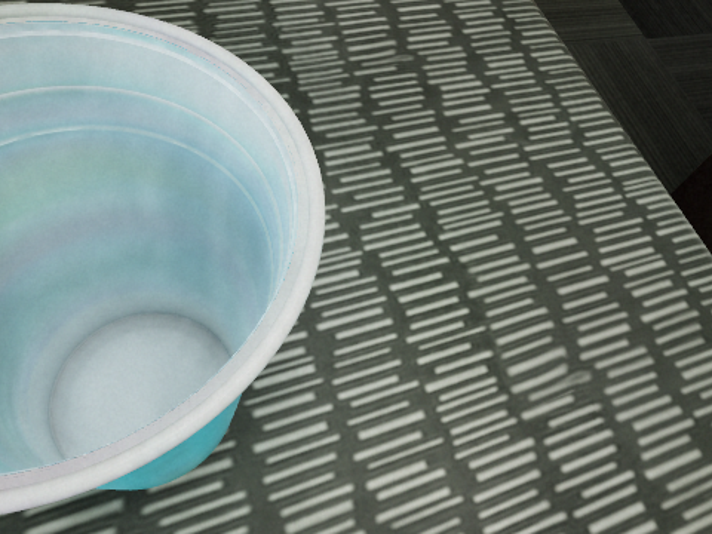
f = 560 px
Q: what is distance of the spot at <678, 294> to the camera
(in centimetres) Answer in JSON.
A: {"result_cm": 25.3}
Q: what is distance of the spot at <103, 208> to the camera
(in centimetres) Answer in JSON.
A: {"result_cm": 15.6}
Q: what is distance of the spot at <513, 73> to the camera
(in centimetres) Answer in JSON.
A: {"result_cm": 30.5}
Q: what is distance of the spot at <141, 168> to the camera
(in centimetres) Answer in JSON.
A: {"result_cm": 14.5}
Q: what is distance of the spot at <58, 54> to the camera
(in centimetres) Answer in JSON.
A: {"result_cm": 11.7}
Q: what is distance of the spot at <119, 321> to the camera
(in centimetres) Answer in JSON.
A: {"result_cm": 20.3}
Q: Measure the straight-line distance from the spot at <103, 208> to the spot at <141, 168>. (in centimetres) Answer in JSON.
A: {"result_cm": 2.1}
